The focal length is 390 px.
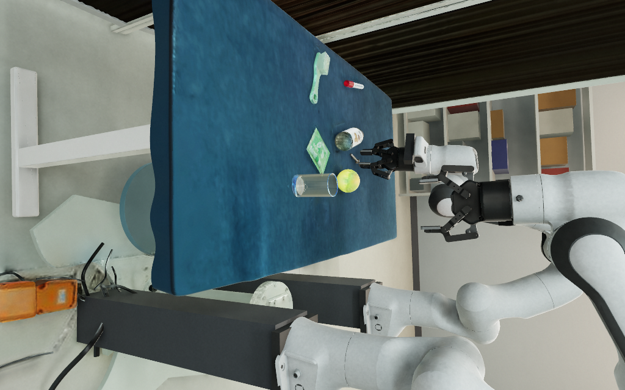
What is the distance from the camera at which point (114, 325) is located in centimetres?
110.0

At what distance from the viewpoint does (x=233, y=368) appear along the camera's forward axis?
0.888 m

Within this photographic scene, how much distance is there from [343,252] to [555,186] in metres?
0.633

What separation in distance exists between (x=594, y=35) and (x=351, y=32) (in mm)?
873

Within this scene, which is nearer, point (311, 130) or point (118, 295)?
point (311, 130)

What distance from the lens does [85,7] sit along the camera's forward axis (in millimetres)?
1165

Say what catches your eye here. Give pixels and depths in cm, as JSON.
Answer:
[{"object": "green packet", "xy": [317, 150], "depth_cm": 102.6}, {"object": "yellow ball", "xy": [353, 181], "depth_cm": 109.4}, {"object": "clear glass cup", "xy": [309, 183], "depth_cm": 89.0}, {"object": "bottle", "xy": [356, 136], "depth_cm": 113.8}, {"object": "light green brush", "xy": [318, 67], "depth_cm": 103.7}]

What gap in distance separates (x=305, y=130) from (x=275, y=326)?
1.567 ft

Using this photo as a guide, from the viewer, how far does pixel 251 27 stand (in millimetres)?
801

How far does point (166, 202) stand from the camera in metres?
0.611

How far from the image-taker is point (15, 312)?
1009 mm

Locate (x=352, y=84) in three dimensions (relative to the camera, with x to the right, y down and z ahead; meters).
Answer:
(0.126, -0.350, 1.219)

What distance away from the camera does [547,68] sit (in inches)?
62.59

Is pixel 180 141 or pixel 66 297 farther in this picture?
pixel 66 297

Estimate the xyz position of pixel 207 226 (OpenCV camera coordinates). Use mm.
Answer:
(-181, 55, 668)

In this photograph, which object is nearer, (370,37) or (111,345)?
(111,345)

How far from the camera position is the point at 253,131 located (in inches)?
31.22

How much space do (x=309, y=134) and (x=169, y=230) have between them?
0.500 meters
